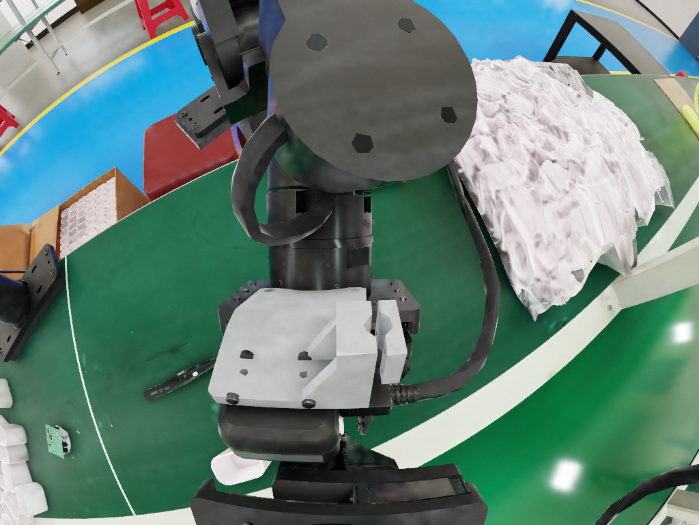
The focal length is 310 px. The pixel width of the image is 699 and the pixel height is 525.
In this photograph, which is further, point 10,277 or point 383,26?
point 10,277

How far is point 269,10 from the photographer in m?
0.07

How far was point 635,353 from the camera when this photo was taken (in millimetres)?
278

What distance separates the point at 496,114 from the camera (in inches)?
11.43

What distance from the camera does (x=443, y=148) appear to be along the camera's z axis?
0.238 feet

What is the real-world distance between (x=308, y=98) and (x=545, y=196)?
0.26 meters

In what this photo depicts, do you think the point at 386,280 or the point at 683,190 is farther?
the point at 683,190

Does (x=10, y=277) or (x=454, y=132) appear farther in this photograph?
(x=10, y=277)

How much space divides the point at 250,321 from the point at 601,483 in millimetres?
465

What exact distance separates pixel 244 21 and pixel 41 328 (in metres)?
0.46

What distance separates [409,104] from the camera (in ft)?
0.22

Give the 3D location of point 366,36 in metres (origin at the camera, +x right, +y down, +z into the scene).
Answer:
(0.004, -0.056, 0.062)

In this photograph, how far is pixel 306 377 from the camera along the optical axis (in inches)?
3.59

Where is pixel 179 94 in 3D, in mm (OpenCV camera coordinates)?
(-978, -962, 1386)

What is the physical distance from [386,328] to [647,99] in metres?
1.02

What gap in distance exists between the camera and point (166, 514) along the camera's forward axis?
0.21m

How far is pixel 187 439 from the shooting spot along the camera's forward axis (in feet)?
0.80
